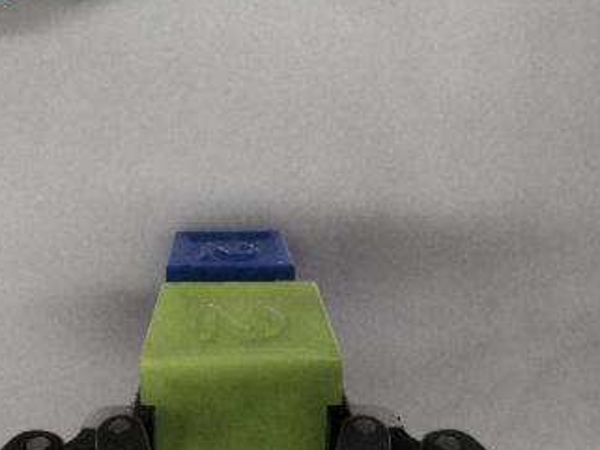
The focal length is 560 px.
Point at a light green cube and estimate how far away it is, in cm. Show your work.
Pixel: (234, 350)
Endpoints: (155, 405), (327, 405)
Size in the image = 327 - 155 = 172 px
Actual size ≈ 4.6 cm
Depth = focal length * actual size / size in the image = 560 * 4.6 / 172 = 15.0 cm
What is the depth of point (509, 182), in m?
0.280
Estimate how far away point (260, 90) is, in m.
0.268
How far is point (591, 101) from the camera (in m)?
0.271
